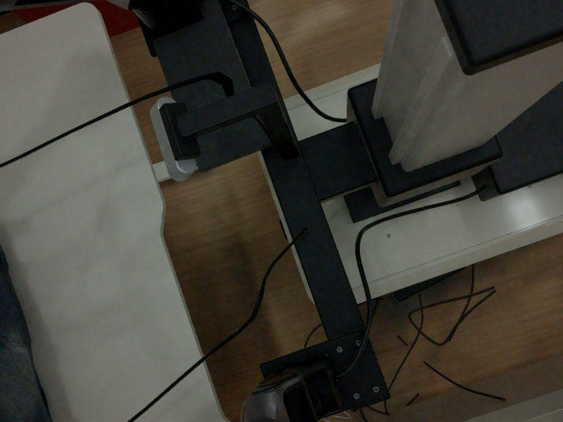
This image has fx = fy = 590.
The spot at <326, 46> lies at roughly 176.6 cm from the camera.
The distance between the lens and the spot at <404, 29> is 52.0 cm.
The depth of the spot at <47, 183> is 104.5 cm.
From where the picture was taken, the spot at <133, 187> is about 102.8 cm away.
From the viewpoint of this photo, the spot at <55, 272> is 103.1 cm away.
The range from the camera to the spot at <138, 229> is 102.2 cm.
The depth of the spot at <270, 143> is 89.3 cm.
